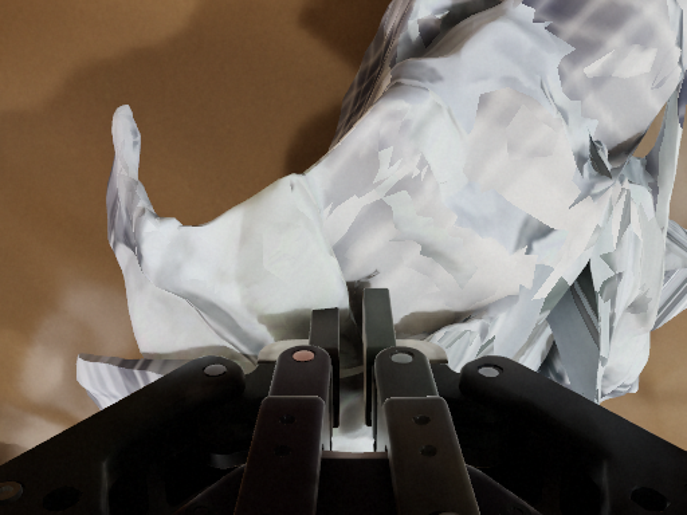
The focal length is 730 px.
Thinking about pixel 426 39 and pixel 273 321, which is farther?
pixel 426 39

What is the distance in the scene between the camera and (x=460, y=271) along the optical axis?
0.21 metres

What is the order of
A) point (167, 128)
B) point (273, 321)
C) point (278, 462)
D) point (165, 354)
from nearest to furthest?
point (278, 462), point (273, 321), point (165, 354), point (167, 128)

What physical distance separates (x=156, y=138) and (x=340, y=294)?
7.90 inches

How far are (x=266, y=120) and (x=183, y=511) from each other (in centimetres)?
26.0

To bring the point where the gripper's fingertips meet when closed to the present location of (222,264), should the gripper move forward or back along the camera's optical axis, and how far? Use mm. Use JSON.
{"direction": "back", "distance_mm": 21}

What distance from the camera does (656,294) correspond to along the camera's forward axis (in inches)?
9.58

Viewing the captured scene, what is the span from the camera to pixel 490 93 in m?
0.20

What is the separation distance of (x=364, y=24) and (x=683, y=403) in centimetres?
26.3

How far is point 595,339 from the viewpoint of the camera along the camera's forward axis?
8.81 inches

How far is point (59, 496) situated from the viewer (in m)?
0.12

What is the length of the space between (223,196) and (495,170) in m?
0.18

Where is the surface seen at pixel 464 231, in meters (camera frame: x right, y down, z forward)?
(0.034, -0.007, 0.201)

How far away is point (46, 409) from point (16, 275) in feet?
0.23

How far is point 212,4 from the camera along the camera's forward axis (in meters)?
0.35

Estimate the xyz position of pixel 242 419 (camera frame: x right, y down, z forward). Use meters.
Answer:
(-0.021, 0.034, 0.152)

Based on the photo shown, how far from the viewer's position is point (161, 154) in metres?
0.35

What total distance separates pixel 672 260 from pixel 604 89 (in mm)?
98

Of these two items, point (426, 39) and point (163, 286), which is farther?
point (426, 39)

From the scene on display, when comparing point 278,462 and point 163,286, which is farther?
point 163,286

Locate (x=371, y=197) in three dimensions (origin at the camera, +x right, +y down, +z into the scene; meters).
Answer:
(0.007, -0.016, 0.195)

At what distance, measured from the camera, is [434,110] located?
18.8 centimetres

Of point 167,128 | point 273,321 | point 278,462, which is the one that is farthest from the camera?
point 167,128

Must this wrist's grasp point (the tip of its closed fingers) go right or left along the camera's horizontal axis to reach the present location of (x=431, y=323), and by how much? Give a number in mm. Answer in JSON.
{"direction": "right", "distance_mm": 24}

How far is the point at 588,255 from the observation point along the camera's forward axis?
0.22 m

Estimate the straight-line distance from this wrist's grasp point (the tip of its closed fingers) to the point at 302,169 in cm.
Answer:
16.4

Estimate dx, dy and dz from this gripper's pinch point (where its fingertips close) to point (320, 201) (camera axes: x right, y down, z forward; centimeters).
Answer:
(-0.8, -3.3, -1.5)
